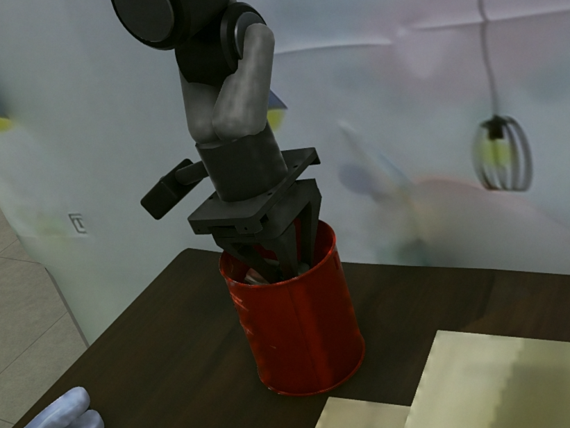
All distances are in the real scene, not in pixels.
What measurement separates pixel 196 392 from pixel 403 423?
0.28 metres

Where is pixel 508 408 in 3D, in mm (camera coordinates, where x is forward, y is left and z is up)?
(293, -95, -83)

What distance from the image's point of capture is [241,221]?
1.599ft

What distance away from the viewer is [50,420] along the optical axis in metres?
0.57

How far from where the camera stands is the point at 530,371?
0.31m

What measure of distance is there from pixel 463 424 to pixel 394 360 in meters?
0.30

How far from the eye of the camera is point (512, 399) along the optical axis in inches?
11.66

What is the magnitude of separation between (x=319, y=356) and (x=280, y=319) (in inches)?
2.02

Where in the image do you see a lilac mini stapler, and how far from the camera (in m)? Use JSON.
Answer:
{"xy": [63, 426], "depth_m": 0.577}

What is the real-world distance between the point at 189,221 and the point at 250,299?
0.08 metres

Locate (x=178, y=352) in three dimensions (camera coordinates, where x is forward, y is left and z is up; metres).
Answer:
(0.672, 0.103, -0.134)

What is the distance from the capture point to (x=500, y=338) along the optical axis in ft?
1.08

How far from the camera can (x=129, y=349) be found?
27.37 inches

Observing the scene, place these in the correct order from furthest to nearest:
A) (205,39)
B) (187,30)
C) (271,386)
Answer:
(271,386), (205,39), (187,30)

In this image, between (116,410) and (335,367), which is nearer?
(335,367)

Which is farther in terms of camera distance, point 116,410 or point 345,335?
point 116,410

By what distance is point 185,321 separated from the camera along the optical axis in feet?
2.34

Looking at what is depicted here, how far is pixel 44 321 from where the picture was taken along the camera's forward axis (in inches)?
85.24

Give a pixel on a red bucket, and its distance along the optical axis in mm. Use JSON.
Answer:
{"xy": [324, 334], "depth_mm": 552}
